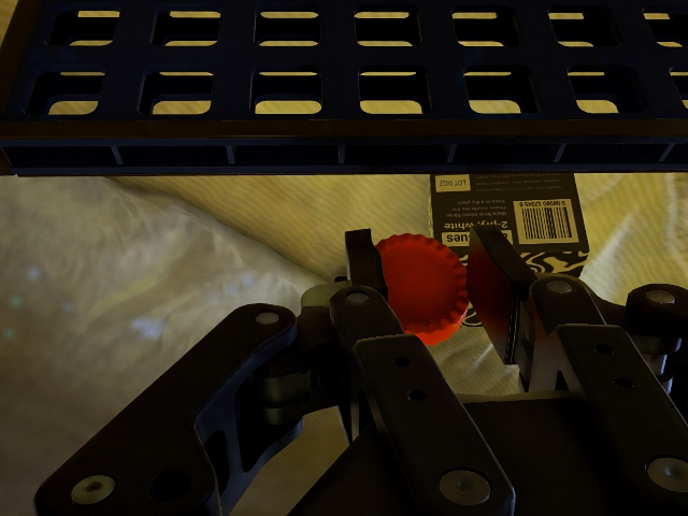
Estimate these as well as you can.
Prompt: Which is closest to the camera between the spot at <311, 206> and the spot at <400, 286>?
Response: The spot at <400, 286>.

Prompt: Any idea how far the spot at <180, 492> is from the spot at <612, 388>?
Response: 0.063m.

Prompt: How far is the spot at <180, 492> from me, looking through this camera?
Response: 0.087m.

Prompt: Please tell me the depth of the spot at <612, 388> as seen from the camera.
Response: 0.093m.

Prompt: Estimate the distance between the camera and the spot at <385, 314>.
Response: 0.122m.

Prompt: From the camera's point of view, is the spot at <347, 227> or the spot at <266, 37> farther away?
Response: The spot at <347, 227>.

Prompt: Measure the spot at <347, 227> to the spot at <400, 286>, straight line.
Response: 0.452m.

